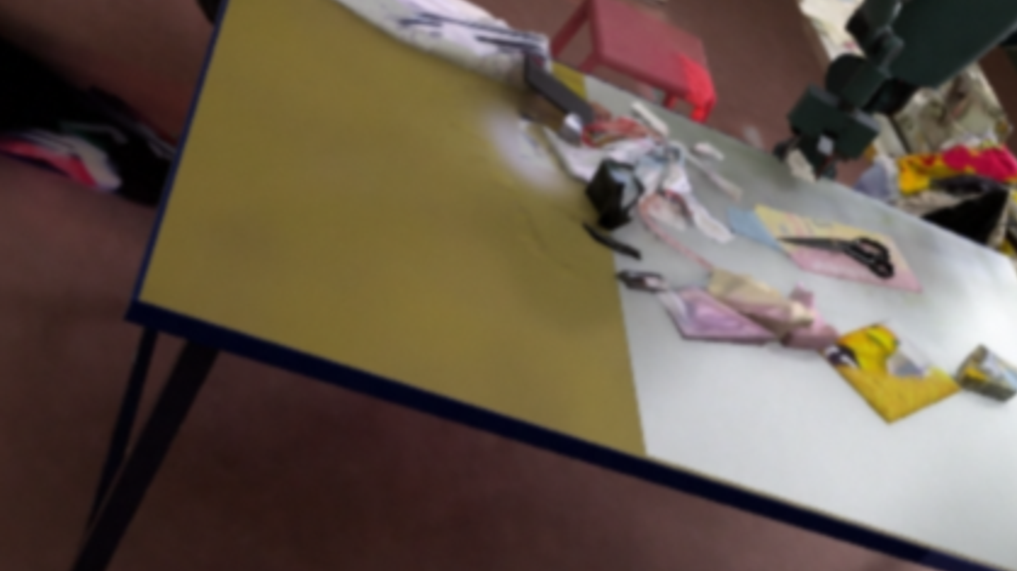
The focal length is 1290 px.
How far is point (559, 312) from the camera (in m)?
1.800
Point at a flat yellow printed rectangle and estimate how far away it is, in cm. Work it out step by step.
Pixel: (916, 382)
Endpoints: (852, 332), (927, 408)
Size in the image = √((927 − 852)² + (408 − 332)²) = 107 px
Actual size ≈ 16.9 cm
Depth = focal length × actual size / size in the image = 1290 × 16.9 / 107 = 203.7 cm
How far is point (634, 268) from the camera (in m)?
1.975
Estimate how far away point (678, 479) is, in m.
1.690
